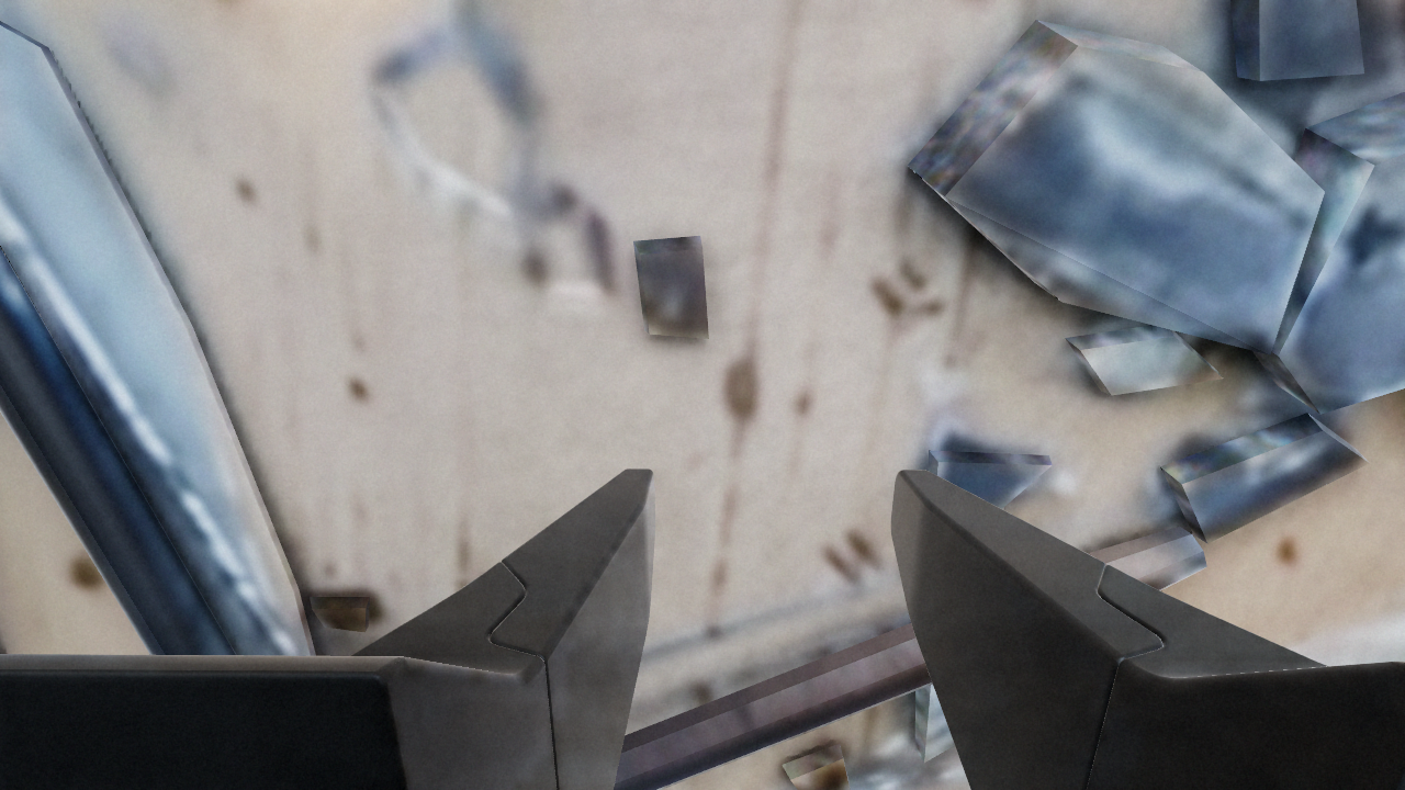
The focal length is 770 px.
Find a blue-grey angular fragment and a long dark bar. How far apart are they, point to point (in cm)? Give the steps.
Blue-grey angular fragment: pixel (1061, 139), depth ≈ 15.3 cm
Long dark bar: pixel (794, 707), depth ≈ 19.1 cm
Gap across the image ≈ 13.8 cm
Depth gap = 19.1 − 15.3 = 3.8 cm
Straight-line distance = √(gap across the image² + depth gap²) = √(13.8² + 3.8²) = 14.3 cm
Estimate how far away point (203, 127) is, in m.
0.166
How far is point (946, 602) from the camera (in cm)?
8.9
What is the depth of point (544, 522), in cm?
19.9
